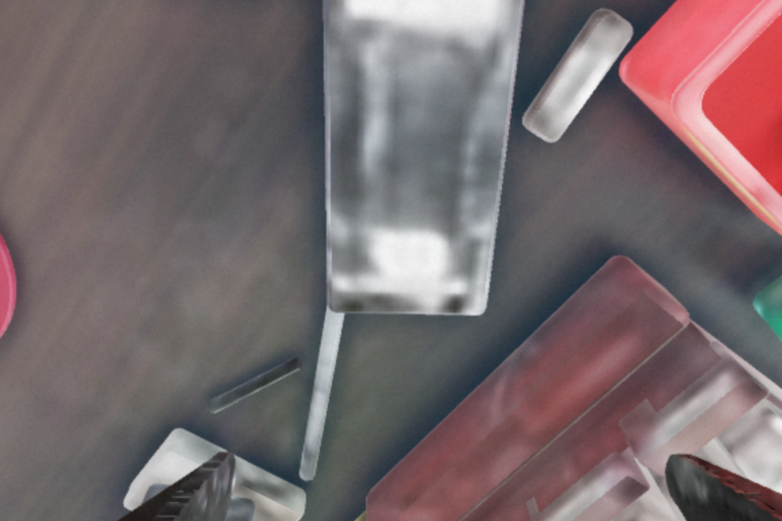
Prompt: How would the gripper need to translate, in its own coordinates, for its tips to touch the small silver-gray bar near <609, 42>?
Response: For the tool tip to get to the small silver-gray bar near <609, 42>, move it 2.1 inches right, 3.4 inches up and 3.1 inches forward.

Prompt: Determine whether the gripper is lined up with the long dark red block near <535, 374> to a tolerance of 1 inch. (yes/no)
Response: no

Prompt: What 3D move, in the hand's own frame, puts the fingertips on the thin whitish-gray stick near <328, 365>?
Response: Using the gripper's own axes, the move from the fingertips to the thin whitish-gray stick near <328, 365> is 1.3 inches left, 0.9 inches down and 4.3 inches forward.

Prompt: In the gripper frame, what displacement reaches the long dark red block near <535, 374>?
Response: In the end effector's frame, the offset from the fingertips to the long dark red block near <535, 374> is 1.6 inches right, 0.9 inches down and 3.7 inches forward.

